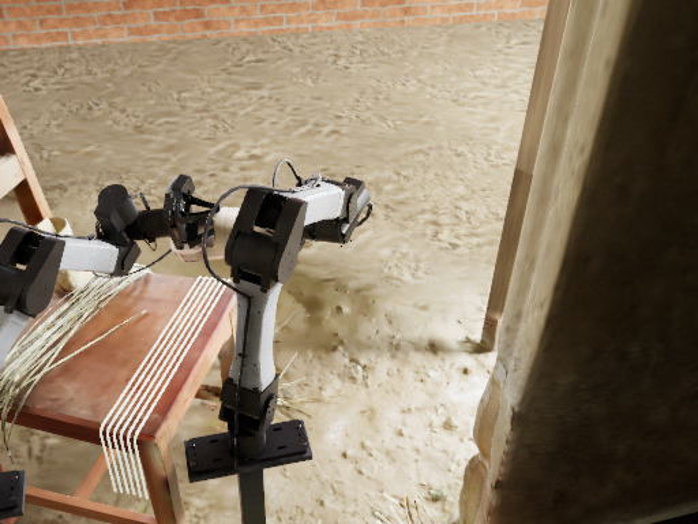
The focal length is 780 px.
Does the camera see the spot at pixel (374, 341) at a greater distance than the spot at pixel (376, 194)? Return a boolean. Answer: False
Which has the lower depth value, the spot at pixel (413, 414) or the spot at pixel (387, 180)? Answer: The spot at pixel (413, 414)
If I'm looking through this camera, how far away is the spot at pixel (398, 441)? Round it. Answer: 198 cm
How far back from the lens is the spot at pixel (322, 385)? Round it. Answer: 212 cm
